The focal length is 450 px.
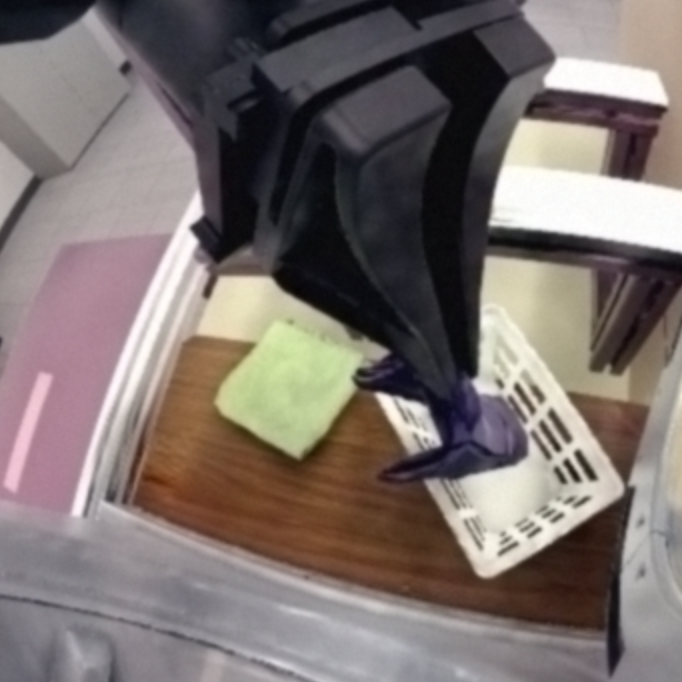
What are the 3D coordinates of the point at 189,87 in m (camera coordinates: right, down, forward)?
(-0.038, -0.064, 0.096)

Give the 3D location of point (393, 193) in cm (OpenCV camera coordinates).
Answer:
(1.0, -2.8, 8.1)

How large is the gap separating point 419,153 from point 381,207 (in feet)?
0.042

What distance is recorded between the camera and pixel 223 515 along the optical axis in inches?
13.41

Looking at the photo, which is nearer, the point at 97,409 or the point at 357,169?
the point at 357,169

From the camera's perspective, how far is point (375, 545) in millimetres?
298

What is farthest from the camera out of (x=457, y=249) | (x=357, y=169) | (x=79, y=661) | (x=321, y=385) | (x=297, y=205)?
(x=321, y=385)

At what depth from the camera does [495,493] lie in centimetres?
28.8

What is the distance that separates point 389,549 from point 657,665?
235 mm

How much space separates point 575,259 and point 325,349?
0.207 metres

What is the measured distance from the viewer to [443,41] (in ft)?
0.218

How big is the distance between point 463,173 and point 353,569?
0.283 m

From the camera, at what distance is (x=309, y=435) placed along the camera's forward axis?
339mm

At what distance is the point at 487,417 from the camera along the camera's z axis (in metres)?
0.205

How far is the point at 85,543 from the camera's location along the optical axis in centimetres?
20.1

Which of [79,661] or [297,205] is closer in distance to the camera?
[297,205]

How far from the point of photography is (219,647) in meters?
0.197
